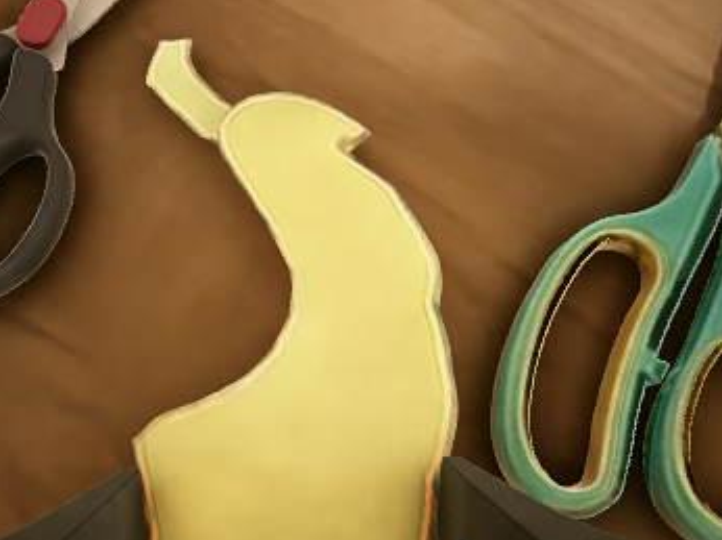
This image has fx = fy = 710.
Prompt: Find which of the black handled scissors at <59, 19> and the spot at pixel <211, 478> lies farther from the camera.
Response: The black handled scissors at <59, 19>.

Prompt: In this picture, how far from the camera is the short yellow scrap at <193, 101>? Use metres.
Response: Approximately 0.180 metres.

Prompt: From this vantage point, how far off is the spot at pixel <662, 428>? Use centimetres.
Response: Approximately 16.2 centimetres.

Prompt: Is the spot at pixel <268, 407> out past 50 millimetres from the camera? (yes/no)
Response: Yes.

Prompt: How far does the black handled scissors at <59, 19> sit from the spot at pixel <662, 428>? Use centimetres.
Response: Approximately 17.4 centimetres.

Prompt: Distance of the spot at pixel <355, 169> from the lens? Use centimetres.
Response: Approximately 14.0 centimetres.

